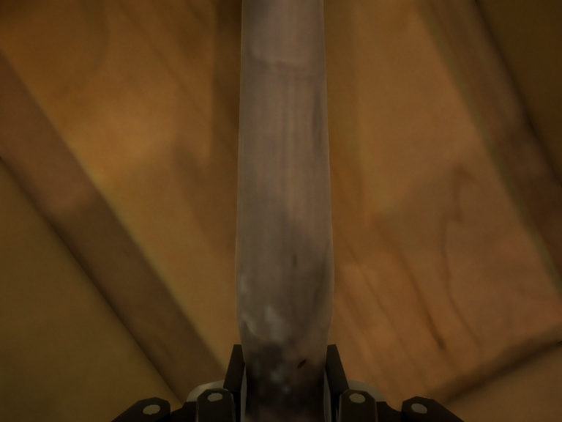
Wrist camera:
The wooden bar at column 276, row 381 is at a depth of 13.7cm.
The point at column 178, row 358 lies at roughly 21.1cm from the camera.
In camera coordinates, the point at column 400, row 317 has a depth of 20.7cm.
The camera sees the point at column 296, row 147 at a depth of 12.8cm.
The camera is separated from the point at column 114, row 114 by 18.7cm.
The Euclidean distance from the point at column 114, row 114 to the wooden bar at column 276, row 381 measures 14.6cm.
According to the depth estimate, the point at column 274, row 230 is 12.9cm from the camera.
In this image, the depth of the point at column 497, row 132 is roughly 19.0cm.
